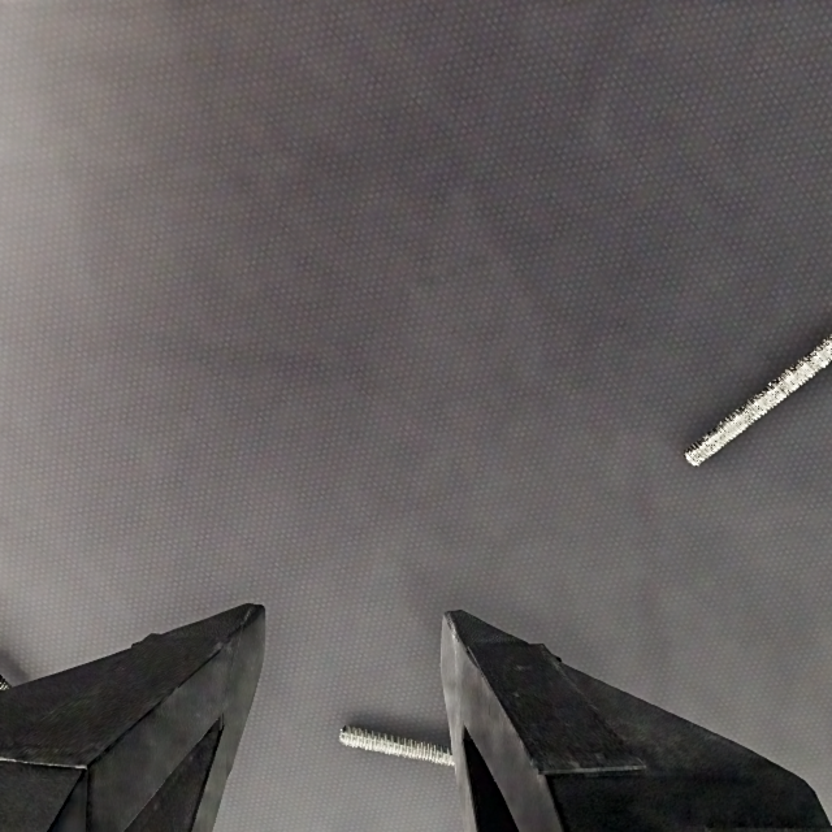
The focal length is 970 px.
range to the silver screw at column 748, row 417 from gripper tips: 0.083m.
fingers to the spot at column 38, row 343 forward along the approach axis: 0.037m.
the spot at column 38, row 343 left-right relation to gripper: Left.
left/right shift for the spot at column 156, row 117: Left by 0.034m.
